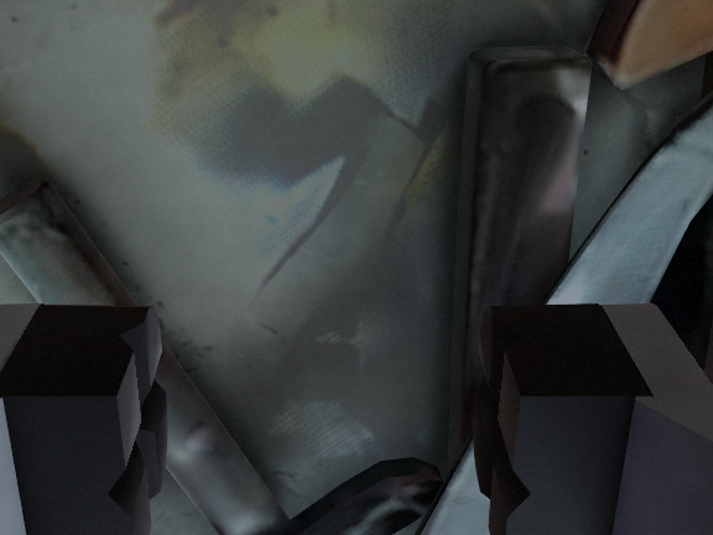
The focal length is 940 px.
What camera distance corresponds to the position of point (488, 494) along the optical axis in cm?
8.5

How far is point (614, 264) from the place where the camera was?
0.277m

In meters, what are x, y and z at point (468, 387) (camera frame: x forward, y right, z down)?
(0.291, 0.034, 0.037)

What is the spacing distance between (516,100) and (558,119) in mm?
13

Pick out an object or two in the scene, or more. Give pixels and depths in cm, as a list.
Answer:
- grey-blue blade (698, 157): 26.9 cm

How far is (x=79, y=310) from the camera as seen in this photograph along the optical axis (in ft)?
0.259

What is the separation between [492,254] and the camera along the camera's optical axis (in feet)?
0.889

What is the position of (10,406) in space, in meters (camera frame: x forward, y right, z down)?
(0.067, -0.025, 0.010)

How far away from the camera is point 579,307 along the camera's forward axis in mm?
81

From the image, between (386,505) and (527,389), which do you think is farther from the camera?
(386,505)

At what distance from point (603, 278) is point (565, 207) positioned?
26 mm

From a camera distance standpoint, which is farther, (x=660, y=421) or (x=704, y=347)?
(x=704, y=347)

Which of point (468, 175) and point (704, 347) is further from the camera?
point (704, 347)

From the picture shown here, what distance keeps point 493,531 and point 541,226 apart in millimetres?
198

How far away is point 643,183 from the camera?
0.268 m

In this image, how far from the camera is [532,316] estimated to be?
0.079 m

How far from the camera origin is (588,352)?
7.4 centimetres

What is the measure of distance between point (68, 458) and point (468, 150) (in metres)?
0.210
